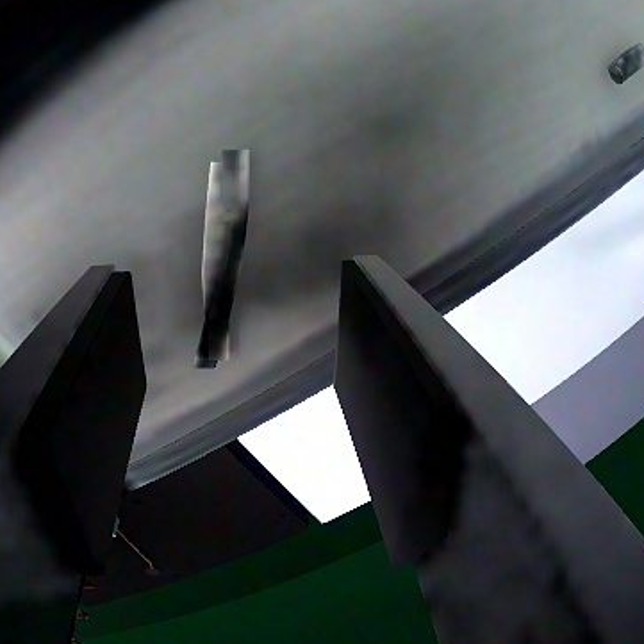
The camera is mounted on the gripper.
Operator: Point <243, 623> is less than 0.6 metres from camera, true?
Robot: no
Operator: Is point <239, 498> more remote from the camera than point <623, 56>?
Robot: yes
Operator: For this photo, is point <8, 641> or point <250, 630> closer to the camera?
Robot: In the comparison between point <8, 641> and point <250, 630>, the closer to the camera is point <8, 641>.
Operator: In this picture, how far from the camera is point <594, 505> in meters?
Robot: The estimated depth of point <594, 505> from the camera is 0.029 metres.
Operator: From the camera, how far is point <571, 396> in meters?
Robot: The camera's distance to point <571, 396> comes out to 0.653 metres.
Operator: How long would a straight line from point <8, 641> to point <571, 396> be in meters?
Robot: The segment joining point <8, 641> and point <571, 396> has a length of 0.761 metres.
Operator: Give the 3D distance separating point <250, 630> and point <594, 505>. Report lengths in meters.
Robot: The actual distance between point <250, 630> and point <594, 505> is close to 1.720 metres.
